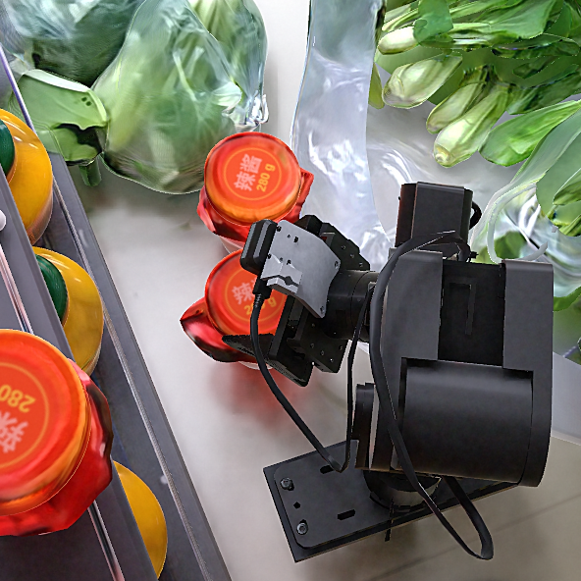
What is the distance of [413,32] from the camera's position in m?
1.260

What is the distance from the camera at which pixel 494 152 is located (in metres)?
1.296

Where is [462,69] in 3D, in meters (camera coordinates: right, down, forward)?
(0.171, -0.220, 1.312)

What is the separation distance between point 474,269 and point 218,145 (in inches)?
18.65

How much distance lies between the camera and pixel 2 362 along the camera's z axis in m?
0.614

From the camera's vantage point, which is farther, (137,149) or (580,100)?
(580,100)

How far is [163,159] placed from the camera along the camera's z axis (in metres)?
1.219

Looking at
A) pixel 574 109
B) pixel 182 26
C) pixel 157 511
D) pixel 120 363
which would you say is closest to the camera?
pixel 157 511

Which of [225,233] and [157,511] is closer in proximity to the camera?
[157,511]

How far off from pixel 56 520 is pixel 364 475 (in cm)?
47.7

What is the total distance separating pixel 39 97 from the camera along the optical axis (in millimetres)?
1227

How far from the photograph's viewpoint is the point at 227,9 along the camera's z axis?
1257 mm

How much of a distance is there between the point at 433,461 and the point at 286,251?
36.3cm

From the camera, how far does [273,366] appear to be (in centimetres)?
107.2

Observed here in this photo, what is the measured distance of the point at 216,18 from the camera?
124.8 cm

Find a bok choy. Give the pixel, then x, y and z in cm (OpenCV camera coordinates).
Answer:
[407, 79], at (11.3, -20.3, 126.9)

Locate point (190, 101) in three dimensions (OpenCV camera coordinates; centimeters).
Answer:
(-9.1, -17.3, 120.5)

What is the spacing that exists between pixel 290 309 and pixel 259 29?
13.85 inches

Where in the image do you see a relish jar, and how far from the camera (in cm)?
(22, 441), 60.0 cm
